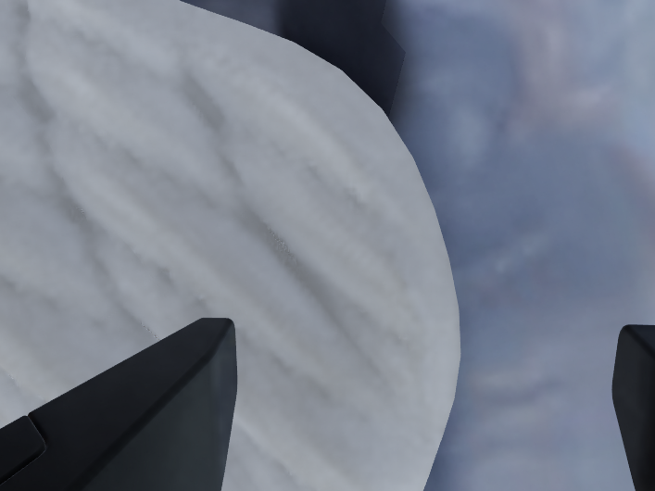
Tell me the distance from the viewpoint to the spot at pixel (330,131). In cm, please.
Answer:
Estimated at 15.9 centimetres.
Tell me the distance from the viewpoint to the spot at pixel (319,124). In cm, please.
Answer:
Estimated at 15.8 centimetres.
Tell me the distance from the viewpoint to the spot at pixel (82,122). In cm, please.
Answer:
Estimated at 16.6 centimetres.
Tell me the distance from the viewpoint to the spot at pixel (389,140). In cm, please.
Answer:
Estimated at 18.5 centimetres.
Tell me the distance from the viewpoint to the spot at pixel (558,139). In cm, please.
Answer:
Estimated at 18.9 centimetres.
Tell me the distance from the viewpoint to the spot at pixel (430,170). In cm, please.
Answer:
Estimated at 19.3 centimetres.
